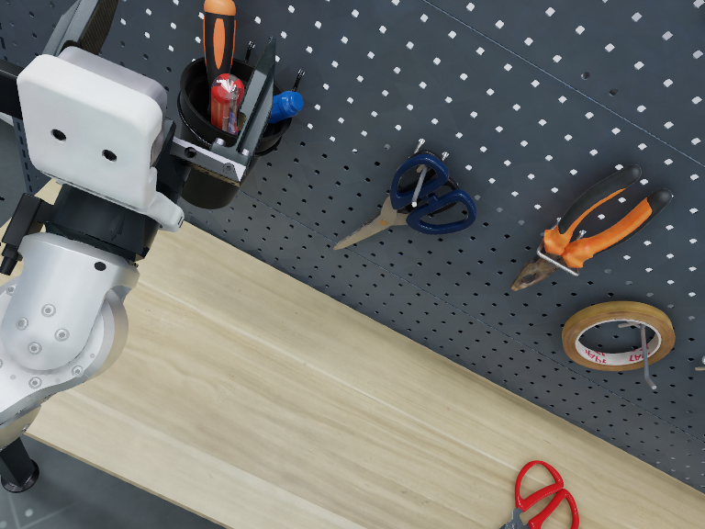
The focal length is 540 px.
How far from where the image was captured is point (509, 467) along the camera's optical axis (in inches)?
26.73

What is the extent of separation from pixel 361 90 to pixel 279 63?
0.258ft

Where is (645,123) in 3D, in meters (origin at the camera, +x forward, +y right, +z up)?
(0.412, 0.225, 0.108)

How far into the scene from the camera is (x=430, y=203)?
1.641ft

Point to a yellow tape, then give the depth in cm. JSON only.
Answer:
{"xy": [657, 319], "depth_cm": 53.1}

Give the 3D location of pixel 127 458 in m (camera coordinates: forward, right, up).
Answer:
(0.531, -0.223, -0.192)

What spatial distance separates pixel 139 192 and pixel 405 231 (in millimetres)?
390

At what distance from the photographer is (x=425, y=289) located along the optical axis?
0.646 metres

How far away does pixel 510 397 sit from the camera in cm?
73.7

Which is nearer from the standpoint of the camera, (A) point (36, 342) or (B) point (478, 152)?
(A) point (36, 342)

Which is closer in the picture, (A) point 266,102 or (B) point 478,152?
(A) point 266,102

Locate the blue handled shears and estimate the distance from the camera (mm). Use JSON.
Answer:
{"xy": [372, 228], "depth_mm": 550}

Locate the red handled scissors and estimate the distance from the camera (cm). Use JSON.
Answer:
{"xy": [538, 518], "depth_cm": 64.6}

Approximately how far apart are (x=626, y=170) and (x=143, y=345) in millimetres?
507

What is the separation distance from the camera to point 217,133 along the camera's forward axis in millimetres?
415

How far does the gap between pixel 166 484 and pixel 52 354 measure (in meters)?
0.348

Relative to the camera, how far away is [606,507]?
699 millimetres

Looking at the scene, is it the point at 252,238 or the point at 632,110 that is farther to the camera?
the point at 252,238

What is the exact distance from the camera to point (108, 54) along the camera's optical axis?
0.543 metres

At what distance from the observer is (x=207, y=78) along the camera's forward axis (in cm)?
44.5
